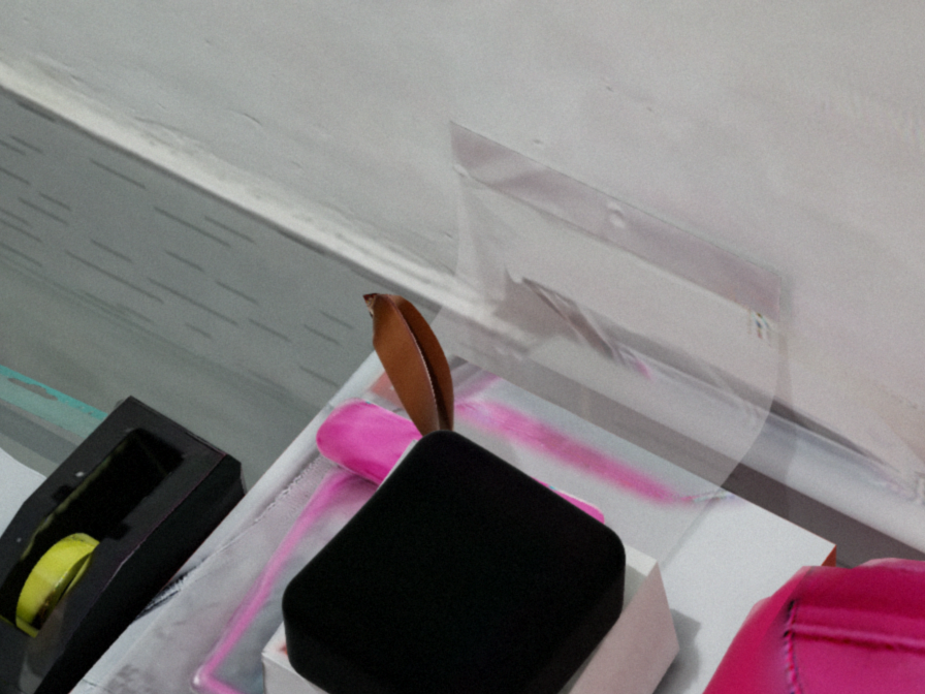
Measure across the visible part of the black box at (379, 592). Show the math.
Real size ~ 9.5 cm
Edge pixels: (306, 680), (494, 454)
Apparent size = sqrt((494 - 306)**2 + (680 - 454)**2) = 294 px
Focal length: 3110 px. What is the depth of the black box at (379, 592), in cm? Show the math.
Depth = focal length * real size / apparent size = 3110 * 9.5 / 294 = 100.5 cm
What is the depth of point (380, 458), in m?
1.125
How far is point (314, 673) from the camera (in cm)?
100.3
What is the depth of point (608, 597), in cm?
100.0
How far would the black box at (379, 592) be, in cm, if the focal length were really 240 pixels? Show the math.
Depth = focal length * real size / apparent size = 240 * 9.5 / 294 = 7.8 cm
